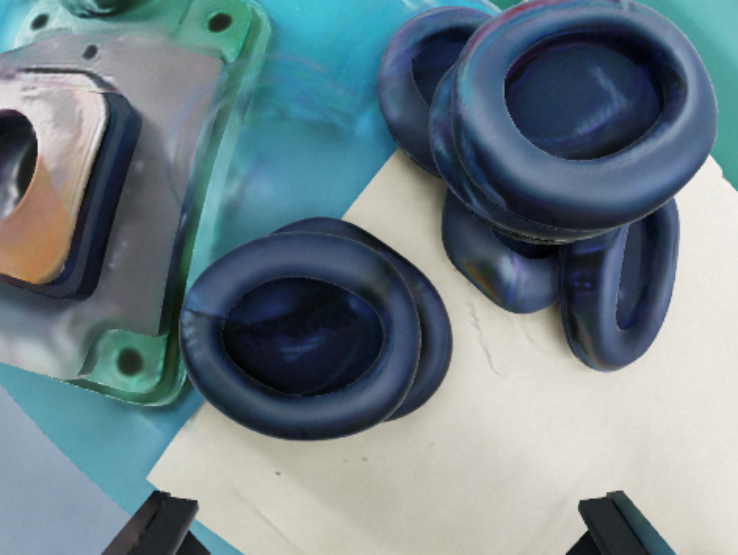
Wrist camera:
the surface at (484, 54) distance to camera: 123 millimetres
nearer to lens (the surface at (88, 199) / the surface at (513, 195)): The surface at (513, 195)
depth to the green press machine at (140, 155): 177 millimetres
